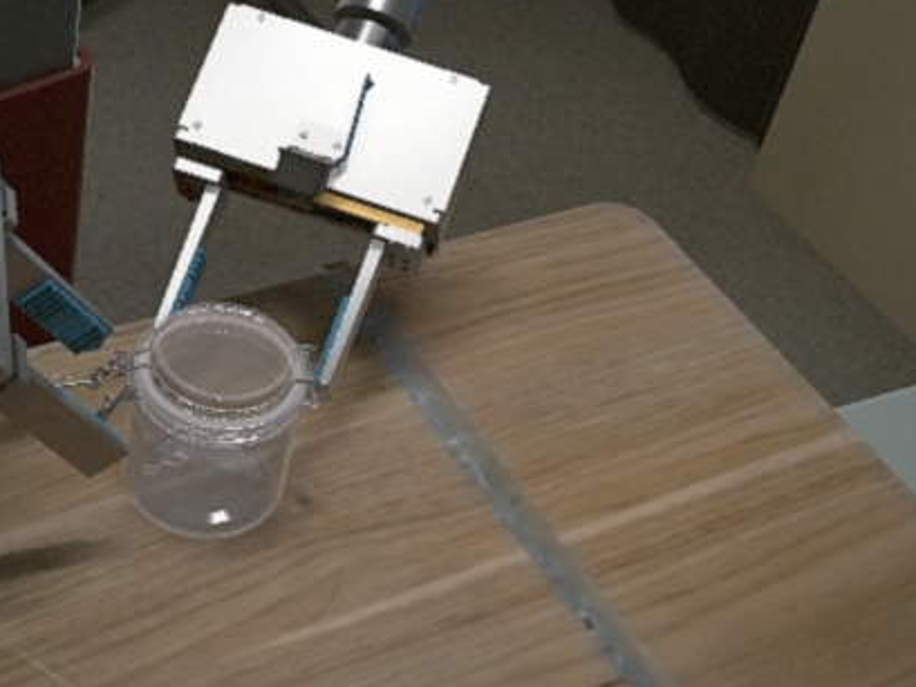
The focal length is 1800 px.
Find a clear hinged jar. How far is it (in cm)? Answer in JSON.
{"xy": [195, 403], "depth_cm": 80.5}
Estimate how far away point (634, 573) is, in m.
0.896
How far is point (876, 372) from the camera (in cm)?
243.8
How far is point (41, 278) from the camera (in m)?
0.831
